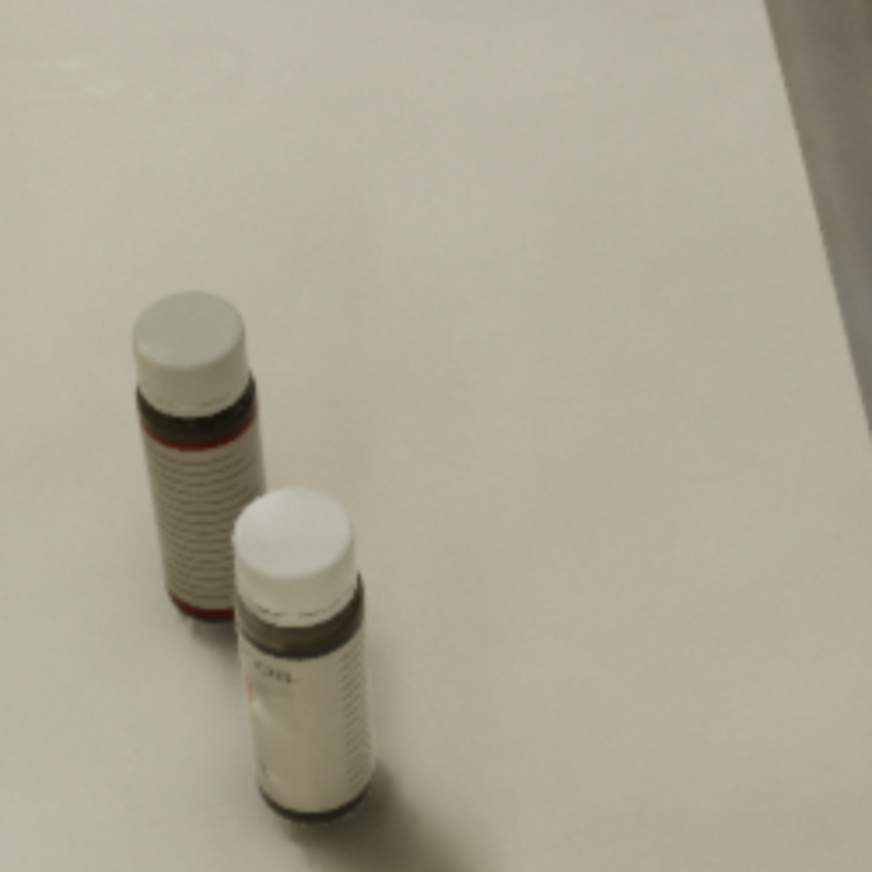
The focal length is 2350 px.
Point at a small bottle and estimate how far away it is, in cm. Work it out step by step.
Position in the image: (299, 744)
Edges: (245, 706), (371, 696)
Span in the image = √((371 − 245)² + (706 − 696)²) = 126 px
Real span ≈ 2.4 cm
Distance = focal length × real span ÷ span in the image = 2350 × 2.4 ÷ 126 = 44.8 cm
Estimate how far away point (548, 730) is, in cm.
48.2
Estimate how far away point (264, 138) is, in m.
0.61
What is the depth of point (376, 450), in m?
0.54
